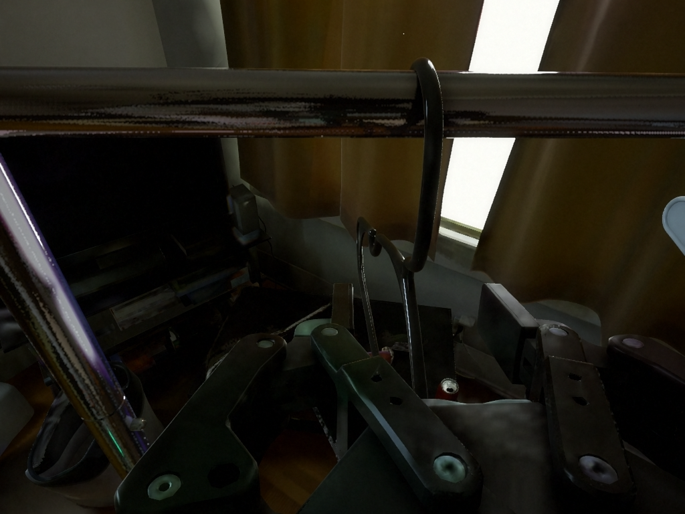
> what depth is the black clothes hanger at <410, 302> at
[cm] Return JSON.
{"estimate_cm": 19.5}
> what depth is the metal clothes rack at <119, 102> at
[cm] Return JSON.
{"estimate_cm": 13.8}
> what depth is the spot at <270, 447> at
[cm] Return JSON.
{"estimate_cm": 170.2}
